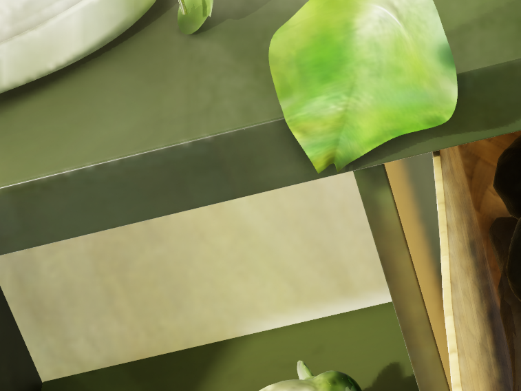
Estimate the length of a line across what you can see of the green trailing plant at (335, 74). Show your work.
Physical size ≈ 8.5 cm
Endpoints: (278, 101), (442, 25)
Size in pixels = sqrt((442 - 278)^2 + (101 - 25)^2) = 181 px
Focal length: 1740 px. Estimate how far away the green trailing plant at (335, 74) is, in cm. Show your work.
Distance from the camera = focal length * physical size / size in pixels = 1740 * 8.5 / 181 = 81.7 cm
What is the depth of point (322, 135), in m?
0.820
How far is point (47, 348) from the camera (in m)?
1.400
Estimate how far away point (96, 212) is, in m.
0.866
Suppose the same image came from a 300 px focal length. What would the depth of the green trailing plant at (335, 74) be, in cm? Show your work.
Distance from the camera = focal length * physical size / size in pixels = 300 * 8.5 / 181 = 14.1 cm
